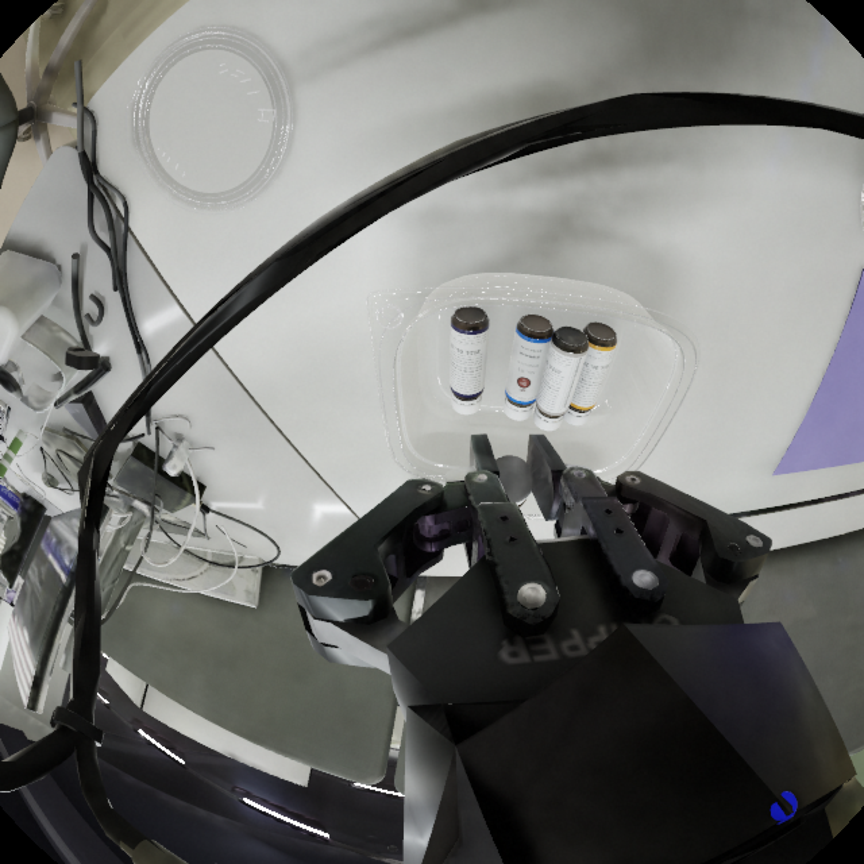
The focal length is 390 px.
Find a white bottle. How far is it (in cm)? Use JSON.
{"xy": [562, 358], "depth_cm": 22.2}
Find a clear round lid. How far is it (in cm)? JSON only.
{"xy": [216, 161], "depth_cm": 17.4}
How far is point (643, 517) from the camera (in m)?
0.125
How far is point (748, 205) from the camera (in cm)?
14.8
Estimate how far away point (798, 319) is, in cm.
19.0
